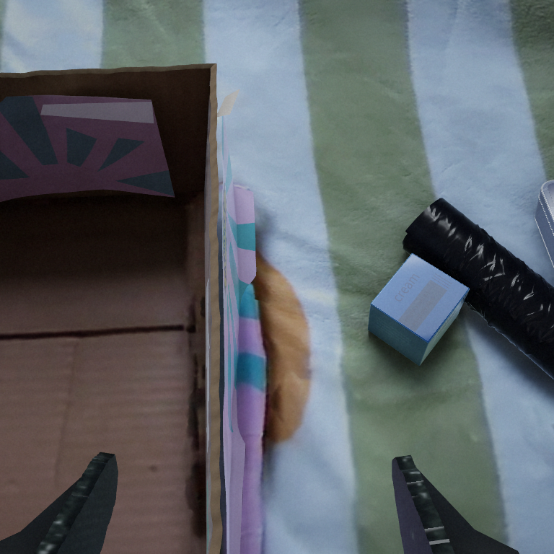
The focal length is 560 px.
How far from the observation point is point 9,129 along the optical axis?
0.932 ft

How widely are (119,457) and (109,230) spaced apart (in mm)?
132

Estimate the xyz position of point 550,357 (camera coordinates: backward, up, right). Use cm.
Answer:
(-28.3, -4.1, 13.9)

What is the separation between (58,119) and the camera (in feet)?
0.92

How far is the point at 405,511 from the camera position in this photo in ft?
0.34

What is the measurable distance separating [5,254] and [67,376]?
87 mm

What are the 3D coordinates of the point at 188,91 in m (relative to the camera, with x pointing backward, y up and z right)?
(-0.274, 0.091, -0.044)

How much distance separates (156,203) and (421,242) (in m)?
0.16

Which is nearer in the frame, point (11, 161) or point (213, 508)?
point (213, 508)

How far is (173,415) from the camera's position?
27.8 centimetres

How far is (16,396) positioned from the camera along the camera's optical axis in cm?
28.1

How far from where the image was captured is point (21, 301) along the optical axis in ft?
1.00

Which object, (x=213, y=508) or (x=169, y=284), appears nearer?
(x=213, y=508)

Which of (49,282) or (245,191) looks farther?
(245,191)

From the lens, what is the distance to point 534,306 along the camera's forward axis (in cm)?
28.7

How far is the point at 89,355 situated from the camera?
292 mm

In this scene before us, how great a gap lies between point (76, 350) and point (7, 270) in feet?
0.22

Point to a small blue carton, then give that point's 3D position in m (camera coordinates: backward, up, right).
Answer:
[399,306], at (-0.282, -0.015, 0.062)
